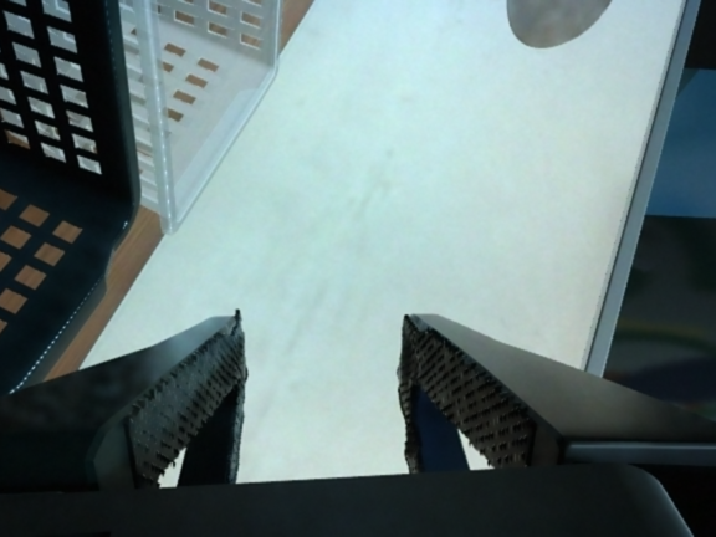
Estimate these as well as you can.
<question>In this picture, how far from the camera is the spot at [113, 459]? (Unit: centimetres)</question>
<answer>about 6.8cm</answer>
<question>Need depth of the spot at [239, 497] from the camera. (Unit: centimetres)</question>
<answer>about 5.9cm</answer>
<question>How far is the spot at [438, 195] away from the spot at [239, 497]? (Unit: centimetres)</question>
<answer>about 61.5cm</answer>
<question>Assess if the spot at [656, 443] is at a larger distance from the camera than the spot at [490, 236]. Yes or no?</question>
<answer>no</answer>
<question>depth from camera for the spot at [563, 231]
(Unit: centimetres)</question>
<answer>about 66.3cm</answer>
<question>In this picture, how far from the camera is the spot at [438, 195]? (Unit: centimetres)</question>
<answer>about 66.3cm</answer>
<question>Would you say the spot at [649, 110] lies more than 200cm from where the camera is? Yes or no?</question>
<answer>no</answer>
